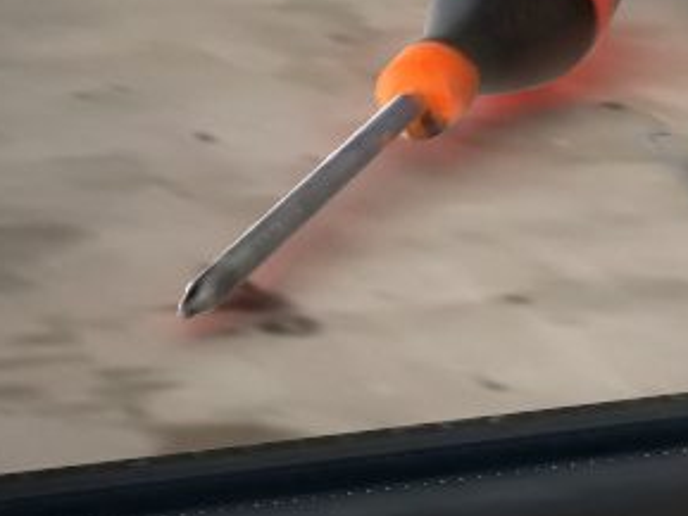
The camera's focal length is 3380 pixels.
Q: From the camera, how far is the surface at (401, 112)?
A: 58.6 cm from the camera.
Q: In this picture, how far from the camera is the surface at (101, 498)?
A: Around 37.6 cm.
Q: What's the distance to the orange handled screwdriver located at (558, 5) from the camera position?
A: Somewhere near 63.2 cm.
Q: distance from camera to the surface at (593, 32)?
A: Somewhere near 64.5 cm.
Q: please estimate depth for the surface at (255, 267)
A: Around 52.7 cm.
